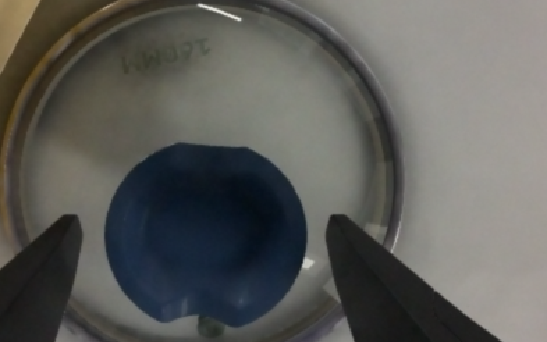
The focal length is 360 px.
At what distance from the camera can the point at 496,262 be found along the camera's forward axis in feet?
0.651

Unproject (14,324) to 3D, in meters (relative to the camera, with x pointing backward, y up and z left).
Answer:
(-0.069, -0.034, 0.059)

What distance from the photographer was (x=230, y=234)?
11.7cm

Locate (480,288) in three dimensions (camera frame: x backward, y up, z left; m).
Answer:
(-0.199, -0.056, -0.092)

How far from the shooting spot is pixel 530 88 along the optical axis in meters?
0.185

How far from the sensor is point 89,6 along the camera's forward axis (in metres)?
0.136

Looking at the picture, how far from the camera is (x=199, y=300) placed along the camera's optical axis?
0.115m

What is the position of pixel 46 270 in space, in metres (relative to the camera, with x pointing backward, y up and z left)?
(-0.081, -0.025, 0.059)

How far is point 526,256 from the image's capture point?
0.659ft

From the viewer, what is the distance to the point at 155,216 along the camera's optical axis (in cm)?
11.0

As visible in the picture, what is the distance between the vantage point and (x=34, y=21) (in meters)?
0.131

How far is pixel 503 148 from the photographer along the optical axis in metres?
0.188
